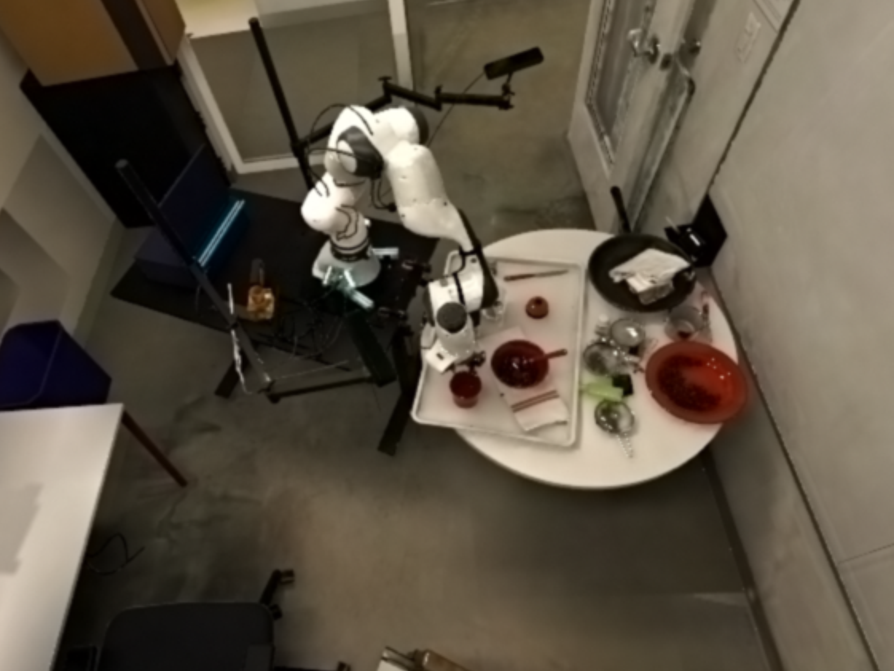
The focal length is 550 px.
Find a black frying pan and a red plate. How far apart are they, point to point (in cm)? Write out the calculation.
Black frying pan: at (604, 284), depth ≈ 174.3 cm
Red plate: at (716, 365), depth ≈ 153.9 cm
Difference across the image ≈ 34.2 cm
Depth difference = 174.3 - 153.9 = 20.4 cm
Straight-line distance = √(difference across the image² + depth difference²) = √(34.2² + 20.4²) = 39.8 cm
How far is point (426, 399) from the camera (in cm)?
161.6
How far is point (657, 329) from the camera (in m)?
1.638
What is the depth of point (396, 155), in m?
1.142
